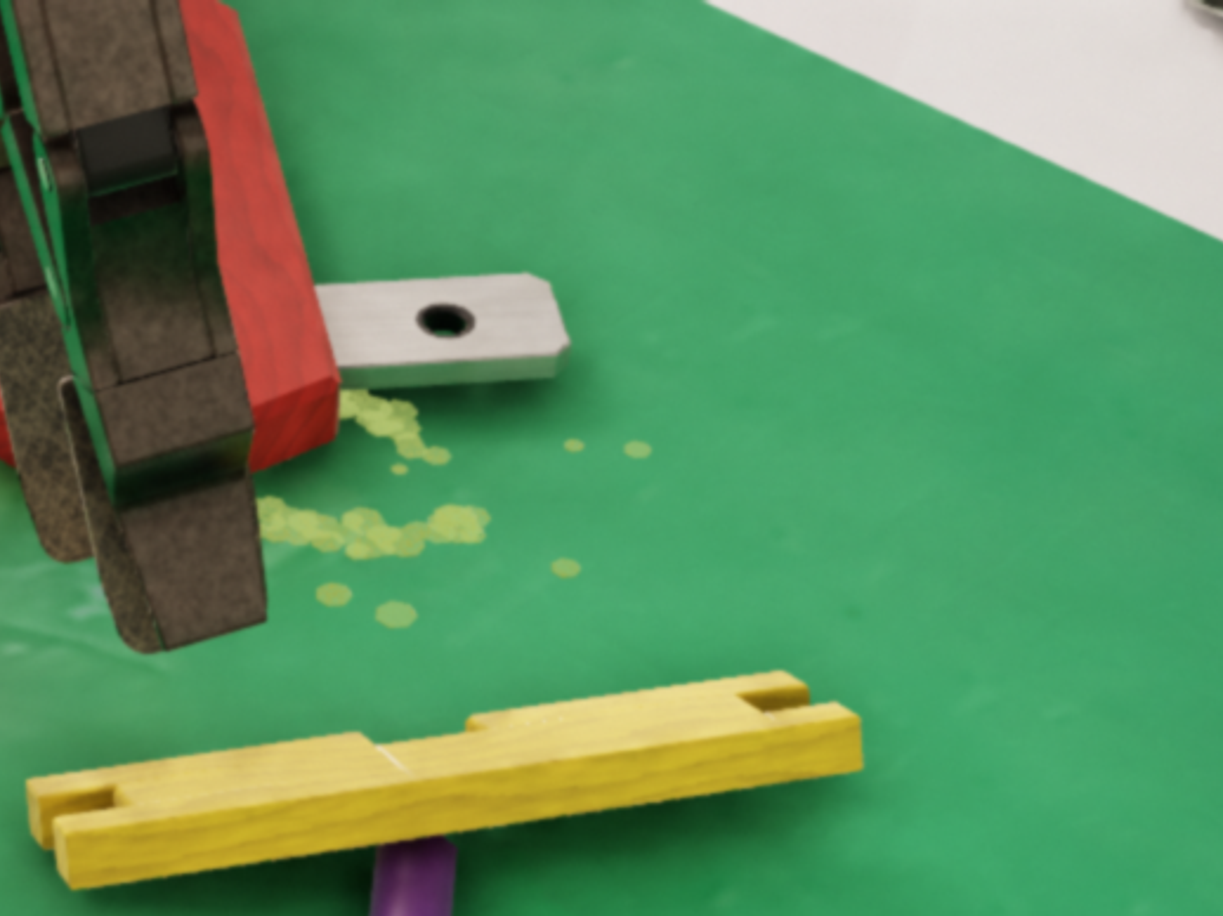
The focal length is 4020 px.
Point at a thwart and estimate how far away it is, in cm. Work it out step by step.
Location: (227, 825)
Edges: (33, 837), (859, 718)
Size in the image = √((859 - 33)² + (837 - 718)²) = 835 px
Real size ≈ 11.5 cm
Depth = focal length · real size / size in the image = 4020 · 11.5 / 835 = 55.4 cm
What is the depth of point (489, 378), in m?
0.64
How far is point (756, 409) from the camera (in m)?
0.65
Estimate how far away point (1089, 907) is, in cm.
56.3
